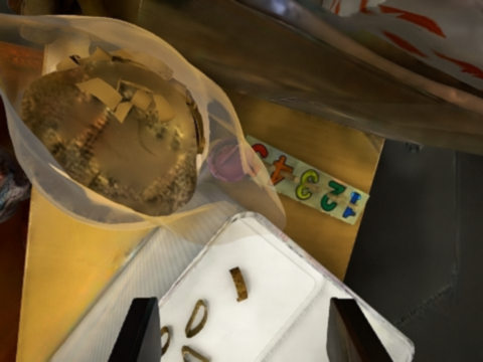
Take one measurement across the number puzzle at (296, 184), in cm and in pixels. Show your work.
Physical span ≈ 4.9 cm
Endpoints: (290, 197), (307, 164)
Span in pixels = √((307 − 290)² + (197 − 164)²) = 37 px
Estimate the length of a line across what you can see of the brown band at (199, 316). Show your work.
Physical span ≈ 5.2 cm
Endpoints: (190, 337), (205, 303)
Span in pixels = √((205 − 190)² + (337 − 303)²) = 37 px
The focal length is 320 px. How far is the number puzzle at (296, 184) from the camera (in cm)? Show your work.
Distance from the camera = focal length × physical span / span in pixels = 320 × 4.9 / 37 = 42.4 cm
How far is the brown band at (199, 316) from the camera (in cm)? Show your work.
Distance from the camera = focal length × physical span / span in pixels = 320 × 5.2 / 37 = 45.0 cm
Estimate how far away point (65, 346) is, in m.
0.382
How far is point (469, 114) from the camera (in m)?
0.171
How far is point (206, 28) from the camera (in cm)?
16.1
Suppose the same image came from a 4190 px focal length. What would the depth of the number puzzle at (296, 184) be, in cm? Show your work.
Distance from the camera = focal length × physical span / span in pixels = 4190 × 4.9 / 37 = 554.9 cm
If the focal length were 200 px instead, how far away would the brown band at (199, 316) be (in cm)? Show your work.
Distance from the camera = focal length × physical span / span in pixels = 200 × 5.2 / 37 = 28.1 cm
